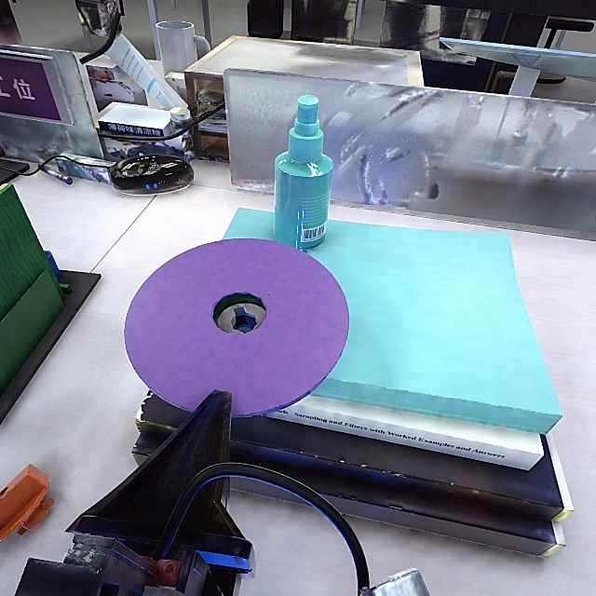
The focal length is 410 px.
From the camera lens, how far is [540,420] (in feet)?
0.845

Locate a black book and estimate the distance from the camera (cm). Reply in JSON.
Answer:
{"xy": [310, 441], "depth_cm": 28.2}

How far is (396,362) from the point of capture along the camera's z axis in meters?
0.274

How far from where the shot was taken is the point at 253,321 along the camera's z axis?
291 mm

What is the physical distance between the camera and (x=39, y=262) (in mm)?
380

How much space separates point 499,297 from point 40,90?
0.626 metres

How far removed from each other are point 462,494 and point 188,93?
615 millimetres

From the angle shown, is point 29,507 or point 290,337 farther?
point 29,507

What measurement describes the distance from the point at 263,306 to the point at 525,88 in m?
0.528

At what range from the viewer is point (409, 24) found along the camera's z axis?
77.1cm

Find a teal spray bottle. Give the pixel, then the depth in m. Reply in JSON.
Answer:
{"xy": [304, 185], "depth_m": 0.315}

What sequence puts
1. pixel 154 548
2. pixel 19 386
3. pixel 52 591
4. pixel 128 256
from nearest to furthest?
1. pixel 52 591
2. pixel 154 548
3. pixel 19 386
4. pixel 128 256

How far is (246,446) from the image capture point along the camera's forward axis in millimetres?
283

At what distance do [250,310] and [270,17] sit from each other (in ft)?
2.485

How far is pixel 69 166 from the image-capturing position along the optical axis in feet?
2.007

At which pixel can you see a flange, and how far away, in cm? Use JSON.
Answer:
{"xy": [182, 304], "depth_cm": 24.6}

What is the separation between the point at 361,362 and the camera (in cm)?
27.2

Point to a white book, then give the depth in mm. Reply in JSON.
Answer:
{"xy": [392, 427], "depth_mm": 271}

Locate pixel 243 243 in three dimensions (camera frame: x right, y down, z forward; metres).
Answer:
(-0.037, -0.037, 0.282)

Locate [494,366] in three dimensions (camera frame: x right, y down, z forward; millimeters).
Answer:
(132, 46, 276)

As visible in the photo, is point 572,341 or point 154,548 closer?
point 154,548

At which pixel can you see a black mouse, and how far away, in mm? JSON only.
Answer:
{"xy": [128, 181], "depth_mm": 574}
